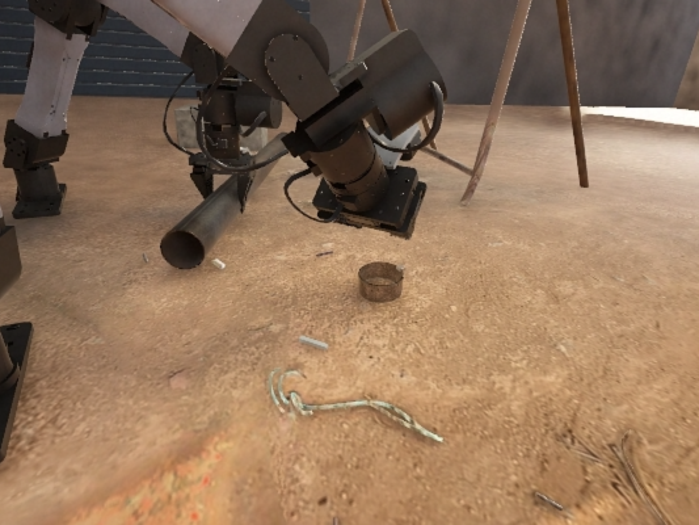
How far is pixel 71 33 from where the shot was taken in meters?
0.705

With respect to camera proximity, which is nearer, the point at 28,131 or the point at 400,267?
the point at 400,267

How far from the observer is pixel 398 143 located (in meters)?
0.444

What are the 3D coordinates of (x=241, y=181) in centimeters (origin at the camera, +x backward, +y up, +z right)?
(-74.1, 13.8, -18.3)

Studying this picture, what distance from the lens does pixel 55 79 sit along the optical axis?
0.742 metres

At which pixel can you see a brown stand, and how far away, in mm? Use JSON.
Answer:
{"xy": [484, 147], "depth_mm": 862}

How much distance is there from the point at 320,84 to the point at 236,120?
45.1cm

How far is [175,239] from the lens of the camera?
0.616 metres

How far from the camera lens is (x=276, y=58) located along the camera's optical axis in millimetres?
304

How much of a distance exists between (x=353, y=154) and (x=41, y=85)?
26.98 inches

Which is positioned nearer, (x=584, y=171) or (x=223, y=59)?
(x=223, y=59)

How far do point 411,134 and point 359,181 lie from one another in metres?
0.103

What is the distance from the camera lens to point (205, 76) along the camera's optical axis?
2.199ft

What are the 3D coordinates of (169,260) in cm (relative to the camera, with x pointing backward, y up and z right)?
(-58.3, 0.2, -23.9)

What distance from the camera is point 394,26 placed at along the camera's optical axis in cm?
137.2

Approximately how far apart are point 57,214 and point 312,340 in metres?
0.621

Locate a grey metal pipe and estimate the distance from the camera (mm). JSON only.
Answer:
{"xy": [206, 231], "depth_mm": 595}

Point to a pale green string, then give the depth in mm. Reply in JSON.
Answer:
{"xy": [345, 406], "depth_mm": 399}

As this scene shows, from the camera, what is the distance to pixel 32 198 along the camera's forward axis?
0.841 meters

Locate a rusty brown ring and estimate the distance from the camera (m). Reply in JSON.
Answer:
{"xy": [384, 295], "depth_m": 0.540}
